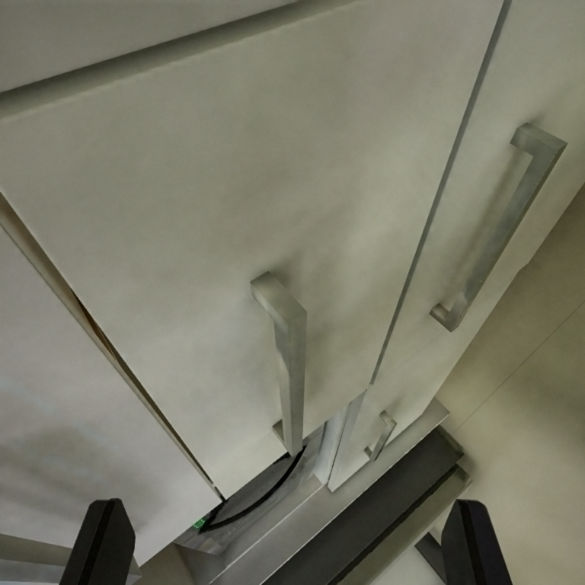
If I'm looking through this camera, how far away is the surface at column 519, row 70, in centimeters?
23.7
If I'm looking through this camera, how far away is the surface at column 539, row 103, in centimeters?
28.5
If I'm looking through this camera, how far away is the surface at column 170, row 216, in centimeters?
14.9
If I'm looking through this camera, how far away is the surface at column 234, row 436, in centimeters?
34.3
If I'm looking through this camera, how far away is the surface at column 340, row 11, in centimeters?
13.7
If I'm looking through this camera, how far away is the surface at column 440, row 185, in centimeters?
28.1
